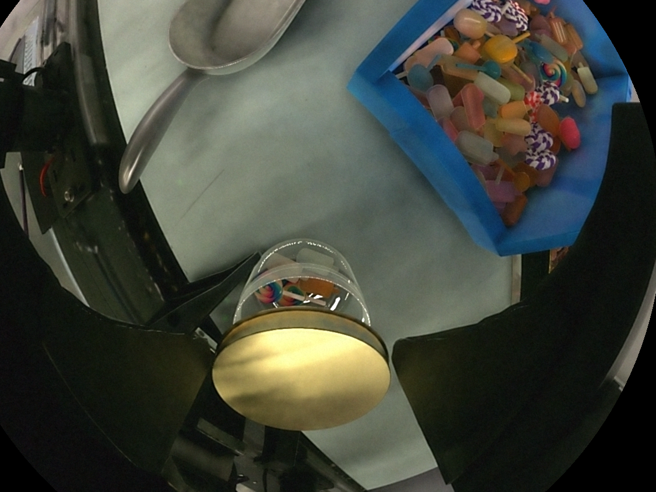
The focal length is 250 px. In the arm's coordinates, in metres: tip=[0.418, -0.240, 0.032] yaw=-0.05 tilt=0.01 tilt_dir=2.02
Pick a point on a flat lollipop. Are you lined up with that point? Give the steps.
Flat lollipop: at (547, 118)
Going straight down, the gripper lands at: (302, 269)
Error right in the image ≈ 0.168 m
Error up in the image ≈ 0.119 m
Image right, in the arm's axes = (cos(yaw), sin(yaw)) = (cos(-0.05), sin(-0.05)) = (0.999, -0.050)
Image up, in the arm's axes = (-sin(yaw), cos(yaw)) = (0.050, 0.999)
Move = error right × image right + error up × image up = 0.168 × (0.999, -0.050) + 0.119 × (0.050, 0.999) = (0.174, 0.110) m
Target = tip + move = (0.418, -0.240) + (0.174, 0.110) = (0.592, -0.130) m
Distance to move = √(0.174² + 0.110²) = 0.206 m
Lined up (within 0.02 m)? 0.206 ≥ 0.02, so no
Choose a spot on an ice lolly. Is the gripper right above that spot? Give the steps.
Ice lolly: at (510, 110)
Going straight down, the gripper lands at: (302, 269)
Error right in the image ≈ 0.138 m
Error up in the image ≈ 0.119 m
Image right, in the arm's axes = (cos(yaw), sin(yaw)) = (cos(-0.05), sin(-0.05)) = (0.999, -0.050)
Image up, in the arm's axes = (-sin(yaw), cos(yaw)) = (0.050, 0.999)
Move = error right × image right + error up × image up = 0.138 × (0.999, -0.050) + 0.119 × (0.050, 0.999) = (0.144, 0.112) m
Target = tip + move = (0.418, -0.240) + (0.144, 0.112) = (0.562, -0.128) m
Distance to move = √(0.144² + 0.112²) = 0.182 m
Lined up (within 0.02 m)? 0.182 ≥ 0.02, so no
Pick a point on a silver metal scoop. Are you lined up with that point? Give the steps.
Silver metal scoop: at (221, 26)
Going straight down, the gripper lands at: (302, 269)
Error right in the image ≈ -0.062 m
Error up in the image ≈ 0.187 m
Image right, in the arm's axes = (cos(yaw), sin(yaw)) = (cos(-0.05), sin(-0.05)) = (0.999, -0.050)
Image up, in the arm's axes = (-sin(yaw), cos(yaw)) = (0.050, 0.999)
Move = error right × image right + error up × image up = -0.062 × (0.999, -0.050) + 0.187 × (0.050, 0.999) = (-0.053, 0.190) m
Target = tip + move = (0.418, -0.240) + (-0.053, 0.190) = (0.365, -0.050) m
Distance to move = √((-0.053)² + 0.190²) = 0.197 m
Lined up (within 0.02 m)? 0.197 ≥ 0.02, so no
